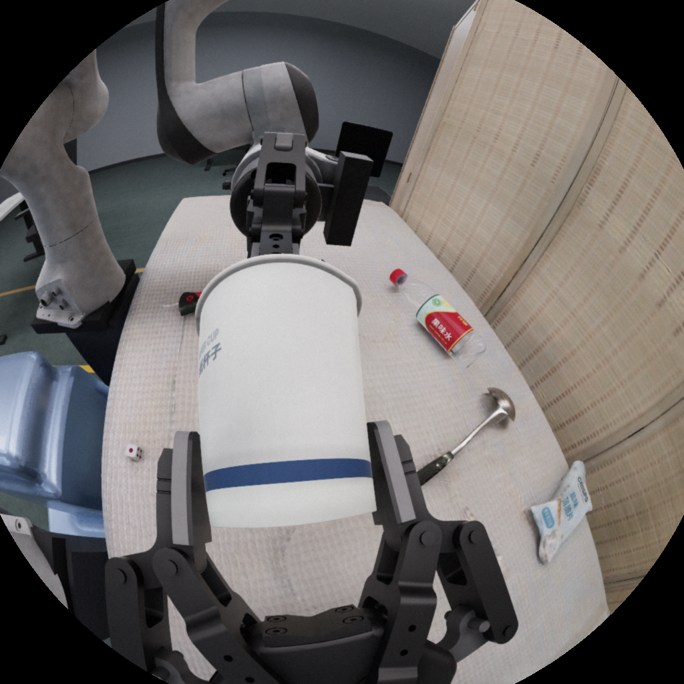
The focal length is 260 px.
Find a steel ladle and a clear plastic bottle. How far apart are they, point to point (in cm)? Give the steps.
Steel ladle: pixel (429, 469), depth ≈ 28.9 cm
Clear plastic bottle: pixel (416, 290), depth ≈ 45.3 cm
Gap across the image ≈ 25.1 cm
Depth gap = 45.3 - 28.9 = 16.4 cm
Distance = √(gap across the image² + depth gap²) = √(25.1² + 16.4²) = 30.0 cm
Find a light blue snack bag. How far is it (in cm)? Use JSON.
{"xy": [563, 522], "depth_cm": 24.6}
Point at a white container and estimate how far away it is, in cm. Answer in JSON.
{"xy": [261, 361], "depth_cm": 7.0}
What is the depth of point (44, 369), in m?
0.236
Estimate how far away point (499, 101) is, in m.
0.386
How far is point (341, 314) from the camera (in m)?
0.092
